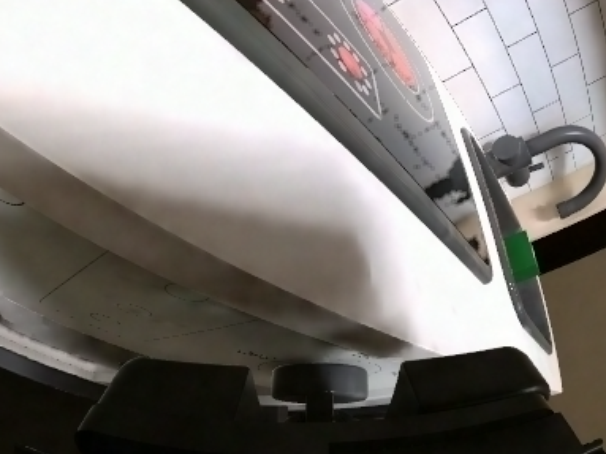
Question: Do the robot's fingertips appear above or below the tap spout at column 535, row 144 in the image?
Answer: below

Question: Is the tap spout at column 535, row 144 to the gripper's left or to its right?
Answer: right

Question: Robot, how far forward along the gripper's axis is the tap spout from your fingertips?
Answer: 23.7 cm

